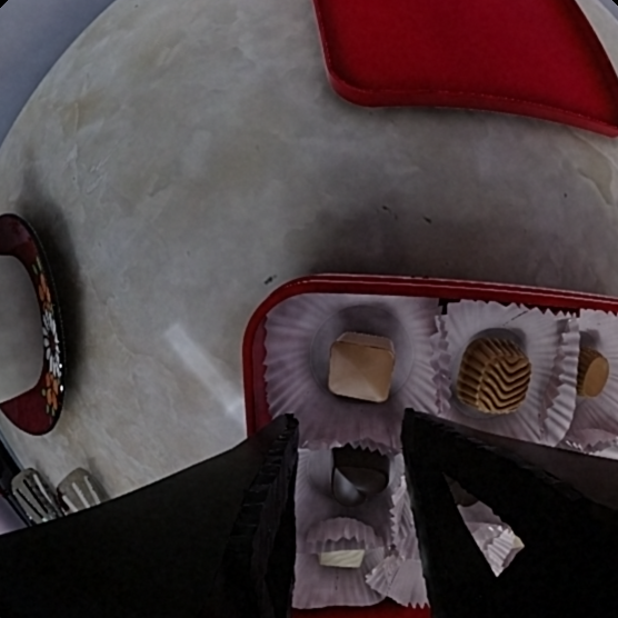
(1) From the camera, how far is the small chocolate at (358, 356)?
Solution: 10.8 cm
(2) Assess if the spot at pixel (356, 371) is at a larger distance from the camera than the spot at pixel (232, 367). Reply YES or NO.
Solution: NO
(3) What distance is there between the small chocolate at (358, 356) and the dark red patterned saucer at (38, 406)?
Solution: 21.7 cm
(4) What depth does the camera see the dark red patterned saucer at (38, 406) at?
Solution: 14.6 cm
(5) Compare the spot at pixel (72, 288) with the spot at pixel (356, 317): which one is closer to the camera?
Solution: the spot at pixel (356, 317)
